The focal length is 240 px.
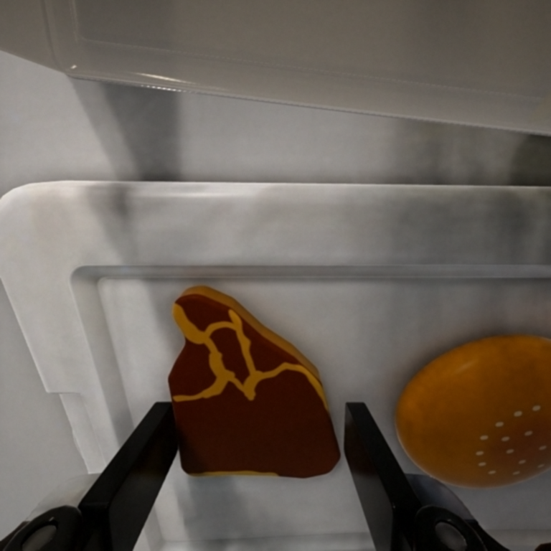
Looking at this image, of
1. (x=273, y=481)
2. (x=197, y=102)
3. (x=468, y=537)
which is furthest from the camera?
(x=273, y=481)

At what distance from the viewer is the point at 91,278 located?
0.239ft

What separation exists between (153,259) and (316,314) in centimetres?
5.3

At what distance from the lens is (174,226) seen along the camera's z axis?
0.215ft

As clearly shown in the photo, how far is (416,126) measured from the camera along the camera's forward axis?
0.231ft

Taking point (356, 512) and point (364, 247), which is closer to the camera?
point (364, 247)

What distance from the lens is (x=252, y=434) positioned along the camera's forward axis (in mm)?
88

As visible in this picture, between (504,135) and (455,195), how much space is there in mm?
28

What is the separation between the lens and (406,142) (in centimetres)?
7.2

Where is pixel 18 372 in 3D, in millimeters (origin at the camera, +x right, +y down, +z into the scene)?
(-107, 40, 100)

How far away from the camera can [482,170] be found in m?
0.07

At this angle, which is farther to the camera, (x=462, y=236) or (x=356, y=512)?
(x=356, y=512)

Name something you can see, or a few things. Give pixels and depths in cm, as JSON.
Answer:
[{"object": "toy bun", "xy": [450, 418], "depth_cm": 8.0}, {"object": "toy steak", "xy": [271, 396], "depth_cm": 8.1}]

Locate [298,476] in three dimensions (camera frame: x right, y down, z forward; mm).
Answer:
(9, 80, 96)

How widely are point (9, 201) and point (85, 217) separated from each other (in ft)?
0.06

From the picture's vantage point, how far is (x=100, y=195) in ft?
0.21

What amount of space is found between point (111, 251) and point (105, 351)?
38mm

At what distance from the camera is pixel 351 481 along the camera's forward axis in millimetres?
113
